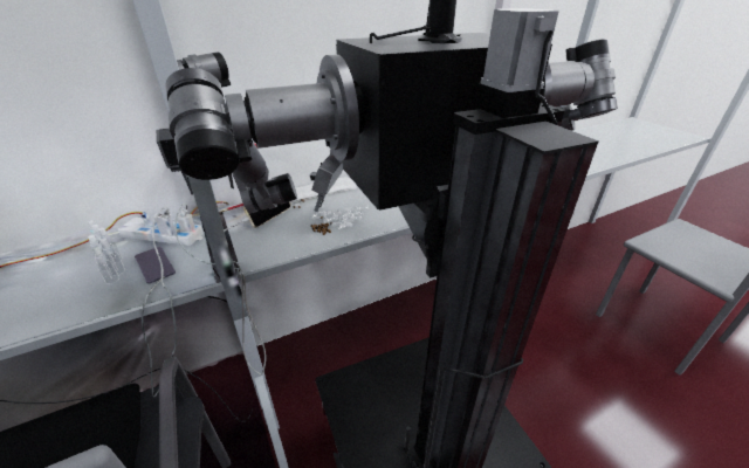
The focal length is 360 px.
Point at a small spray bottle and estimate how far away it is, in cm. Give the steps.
Location: (108, 269)
Opposite edges: (95, 247), (113, 283)
Span in pixels = √((113 - 95)² + (283 - 247)²) = 40 px
Physical span ≈ 10.5 cm
Distance = focal length × physical span / span in pixels = 360 × 10.5 / 40 = 94.5 cm
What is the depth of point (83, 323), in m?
0.81
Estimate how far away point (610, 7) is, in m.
1.63
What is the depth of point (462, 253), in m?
0.54
